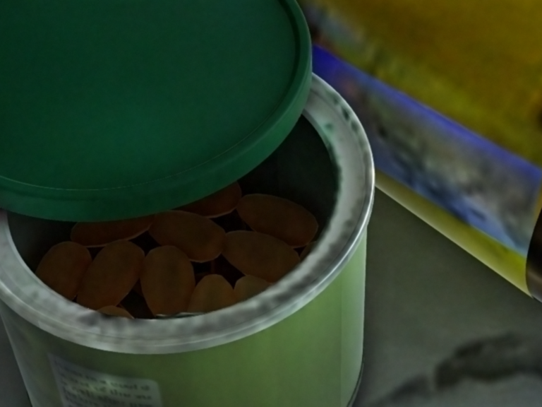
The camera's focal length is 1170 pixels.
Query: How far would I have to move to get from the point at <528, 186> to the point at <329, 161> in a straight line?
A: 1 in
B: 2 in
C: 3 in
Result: B
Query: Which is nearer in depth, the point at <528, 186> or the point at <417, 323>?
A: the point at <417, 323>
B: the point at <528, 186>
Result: B
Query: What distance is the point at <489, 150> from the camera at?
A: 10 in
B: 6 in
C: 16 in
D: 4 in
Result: A
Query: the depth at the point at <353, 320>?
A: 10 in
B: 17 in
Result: A
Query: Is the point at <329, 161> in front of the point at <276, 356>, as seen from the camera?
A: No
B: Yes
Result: A
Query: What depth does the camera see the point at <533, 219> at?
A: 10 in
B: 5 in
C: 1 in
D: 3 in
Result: A
